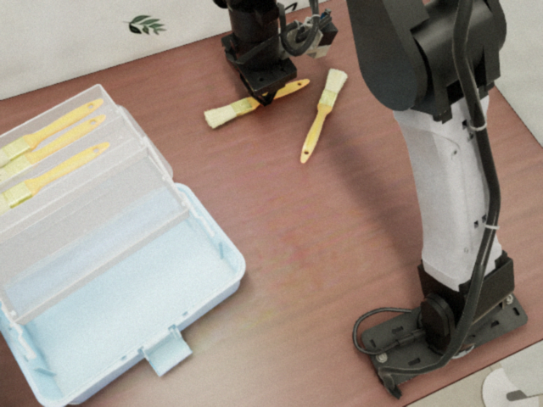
Q: what is distance of point (x=290, y=229) to the camera
(in cm)
A: 70.0 cm from the camera.
Q: What's the camera's distance to point (x=8, y=80) (cm)?
A: Looks like 74.7 cm.
Q: Give me the range from the camera to the yellow paintbrush at (x=250, y=103). (in cm)
A: It's 77.1 cm away.
Q: What's the distance from my viewpoint to point (x=264, y=164) (cm)?
A: Around 74.2 cm.
